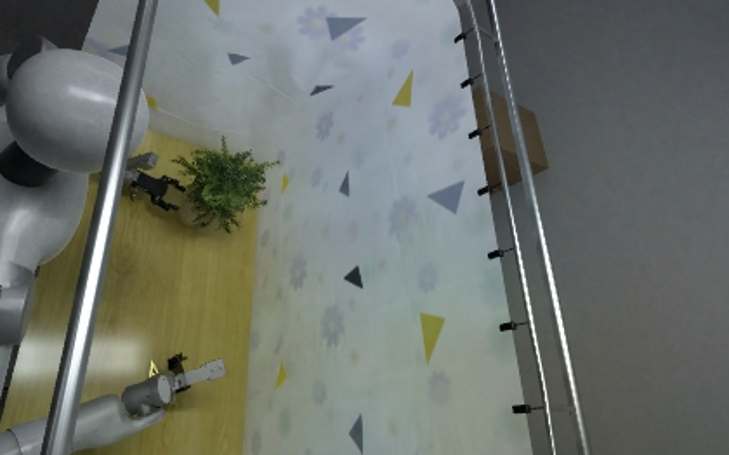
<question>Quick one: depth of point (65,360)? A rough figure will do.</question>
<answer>around 0.4 metres</answer>
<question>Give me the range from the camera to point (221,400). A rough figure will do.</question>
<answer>around 1.4 metres</answer>
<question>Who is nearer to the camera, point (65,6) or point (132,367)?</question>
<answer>point (132,367)</answer>
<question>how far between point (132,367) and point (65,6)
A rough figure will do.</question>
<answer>around 1.9 metres</answer>
